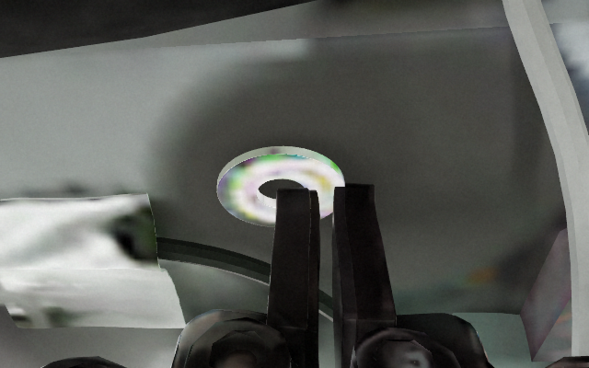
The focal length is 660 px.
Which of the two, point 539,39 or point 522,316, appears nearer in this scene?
point 539,39

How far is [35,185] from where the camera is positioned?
11.9 cm

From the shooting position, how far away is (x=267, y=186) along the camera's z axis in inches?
4.70

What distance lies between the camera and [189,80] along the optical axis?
98mm

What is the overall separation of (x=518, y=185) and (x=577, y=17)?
0.121 ft

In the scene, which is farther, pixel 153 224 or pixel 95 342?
pixel 95 342

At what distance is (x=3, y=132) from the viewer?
108 mm

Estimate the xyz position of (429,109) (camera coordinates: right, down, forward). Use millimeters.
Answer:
(21, -12, 103)

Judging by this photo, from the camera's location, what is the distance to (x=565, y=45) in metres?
0.093

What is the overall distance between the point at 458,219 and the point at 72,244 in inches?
2.93

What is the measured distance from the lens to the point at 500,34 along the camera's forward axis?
9.1 centimetres

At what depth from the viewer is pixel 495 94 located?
3.96 inches

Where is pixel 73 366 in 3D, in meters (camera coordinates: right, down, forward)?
(-0.025, 0.021, 0.076)

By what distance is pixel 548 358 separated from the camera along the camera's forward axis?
0.151m

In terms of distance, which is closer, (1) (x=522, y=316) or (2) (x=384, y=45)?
(2) (x=384, y=45)

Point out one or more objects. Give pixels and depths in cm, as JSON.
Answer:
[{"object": "washer", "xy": [241, 204], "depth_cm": 11.8}]

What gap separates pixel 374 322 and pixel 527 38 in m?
0.043

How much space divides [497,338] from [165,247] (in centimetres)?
8.2
